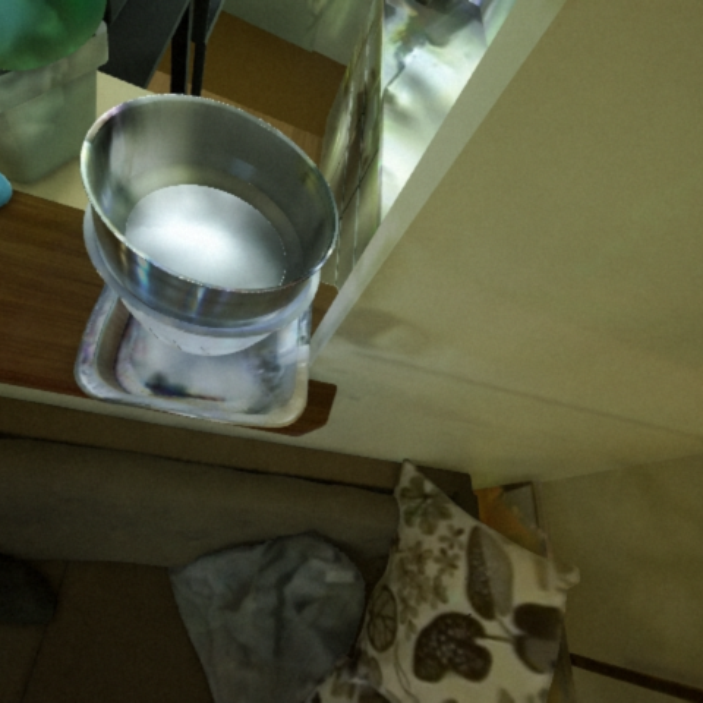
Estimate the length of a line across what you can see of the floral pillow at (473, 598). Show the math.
Real size ≈ 36.5 cm
Opposite edges: (382, 576), (563, 620)
Size in the image = sqrt((563 - 382)^2 + (620 - 576)^2) = 186 px
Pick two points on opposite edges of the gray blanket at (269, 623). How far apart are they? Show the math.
Real size ≈ 40.3 cm
Opposite edges: (191, 642), (366, 601)
Size in the image = sqrt((366 - 191)^2 + (642 - 601)^2) = 180 px
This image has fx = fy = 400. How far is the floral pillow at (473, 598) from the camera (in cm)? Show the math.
Distance = focal length * real size / size in the image = 400 * 36.5 / 186 = 78.5 cm
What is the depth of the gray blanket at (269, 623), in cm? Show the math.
Distance = focal length * real size / size in the image = 400 * 40.3 / 180 = 89.6 cm
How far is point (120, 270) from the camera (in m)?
0.370
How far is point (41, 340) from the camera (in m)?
0.487
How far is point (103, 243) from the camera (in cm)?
36.6
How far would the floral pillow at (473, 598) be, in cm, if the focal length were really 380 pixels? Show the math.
Distance = focal length * real size / size in the image = 380 * 36.5 / 186 = 74.6 cm
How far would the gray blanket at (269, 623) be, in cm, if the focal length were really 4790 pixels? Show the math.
Distance = focal length * real size / size in the image = 4790 * 40.3 / 180 = 1072.4 cm
